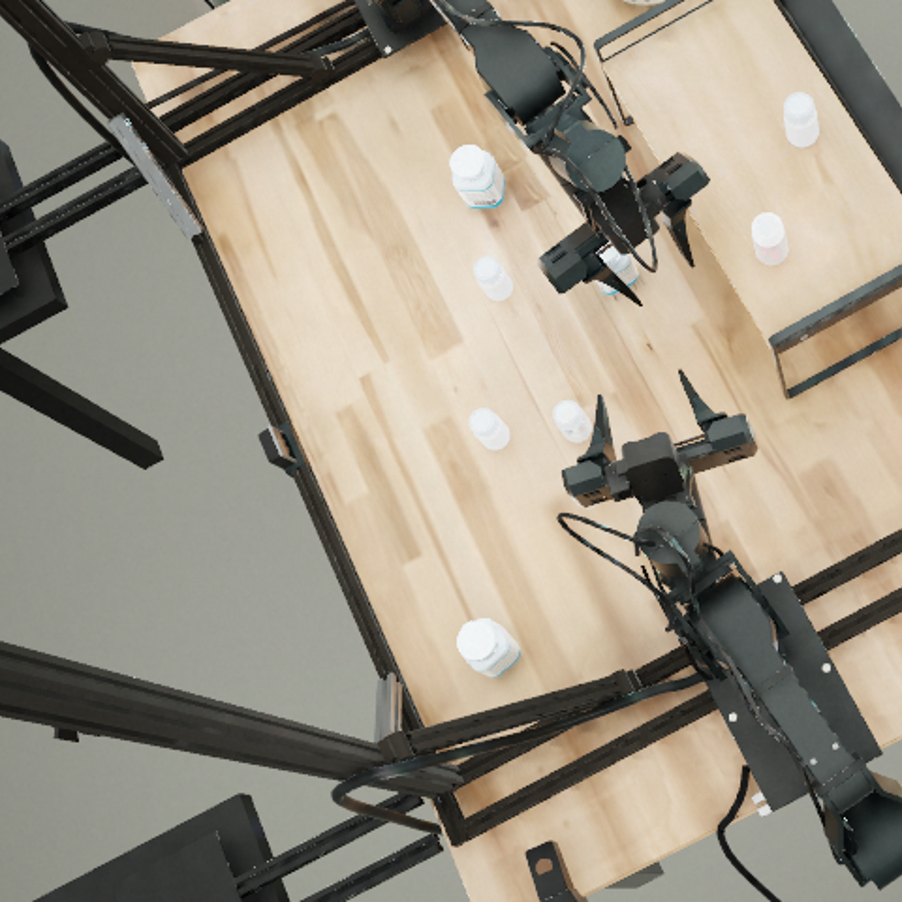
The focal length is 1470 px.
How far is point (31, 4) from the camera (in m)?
1.535
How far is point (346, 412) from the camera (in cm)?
172.4
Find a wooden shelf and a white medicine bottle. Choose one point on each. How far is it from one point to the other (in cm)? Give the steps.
Wooden shelf: at (709, 77), depth ≈ 158.7 cm
White medicine bottle: at (491, 666), depth ≈ 154.6 cm
Gap in the image plane ≈ 67.2 cm
Depth gap = 158.7 - 154.6 = 4.1 cm
Distance = √(gap in the image plane² + depth gap²) = √(67.2² + 4.1²) = 67.3 cm
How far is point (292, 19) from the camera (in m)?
1.900
